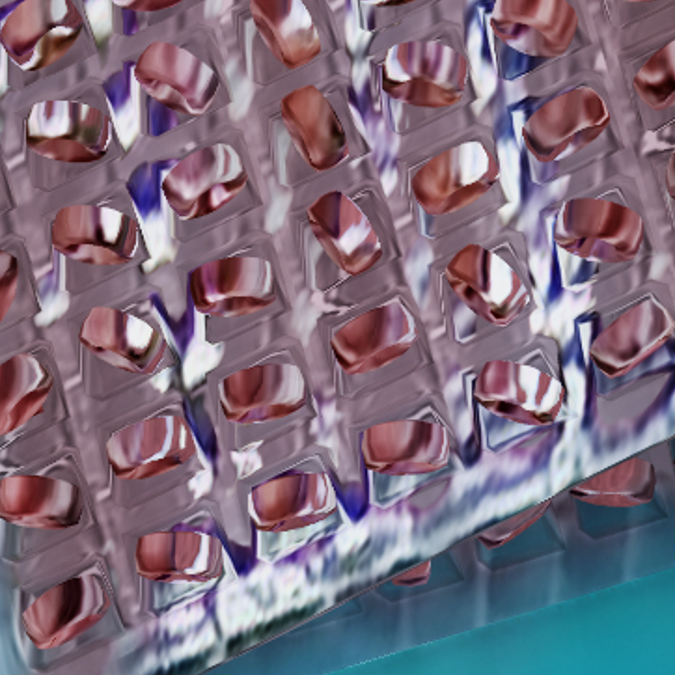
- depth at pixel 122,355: 510 mm
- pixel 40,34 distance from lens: 521 mm
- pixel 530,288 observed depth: 528 mm
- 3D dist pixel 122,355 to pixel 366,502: 84 mm
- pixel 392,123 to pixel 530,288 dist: 66 mm
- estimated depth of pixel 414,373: 520 mm
